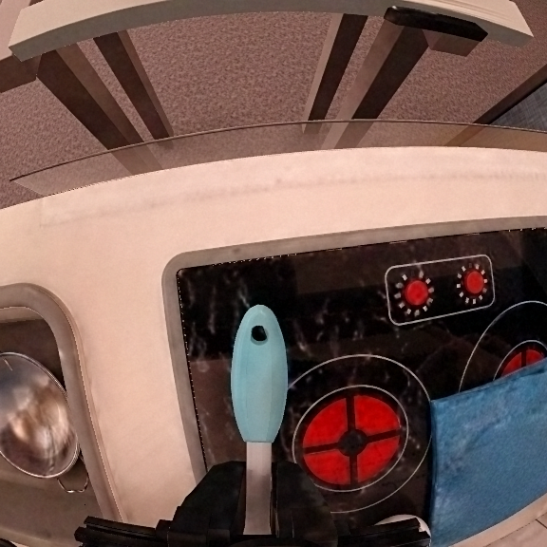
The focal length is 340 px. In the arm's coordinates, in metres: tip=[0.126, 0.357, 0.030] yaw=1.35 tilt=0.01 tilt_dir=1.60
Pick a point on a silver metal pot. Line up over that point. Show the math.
Silver metal pot: pixel (26, 414)
Spot straight below the gripper: (257, 440)
Error right in the picture ~ -0.184 m
Error up in the picture ~ -0.028 m (measured parallel to the ground, though from here the point appears above the landing spot)
Picture right, in the arm's axes = (cos(yaw), sin(yaw)) = (cos(1.35), sin(1.35)) = (0.219, 0.976)
Picture up, in the arm's axes = (-sin(yaw), cos(yaw)) = (-0.976, 0.219)
Move = error right * picture right + error up * picture up = -0.184 * (0.219, 0.976) + (-0.028) * (-0.976, 0.219) = (-0.013, -0.186) m
Goal = tip + move = (0.126, 0.357) + (-0.013, -0.186) = (0.113, 0.171) m
Length of the move = sqrt((-0.013)**2 + (-0.186)**2) = 0.186 m
Lined up to begin with (within 0.02 m)? 0.186 >= 0.02, so no
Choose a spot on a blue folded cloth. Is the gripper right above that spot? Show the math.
Blue folded cloth: pixel (506, 465)
Spot straight below the gripper: (257, 440)
Error right in the picture ~ 0.151 m
Error up in the picture ~ -0.035 m
Picture right, in the arm's axes = (cos(yaw), sin(yaw)) = (cos(1.35), sin(1.35)) = (0.219, 0.976)
Picture up, in the arm's axes = (-sin(yaw), cos(yaw)) = (-0.976, 0.219)
Move = error right * picture right + error up * picture up = 0.151 * (0.219, 0.976) + (-0.035) * (-0.976, 0.219) = (0.067, 0.140) m
Goal = tip + move = (0.126, 0.357) + (0.067, 0.140) = (0.193, 0.497) m
Length of the move = sqrt(0.067**2 + 0.140**2) = 0.155 m
Lined up (within 0.02 m)? 0.155 >= 0.02, so no
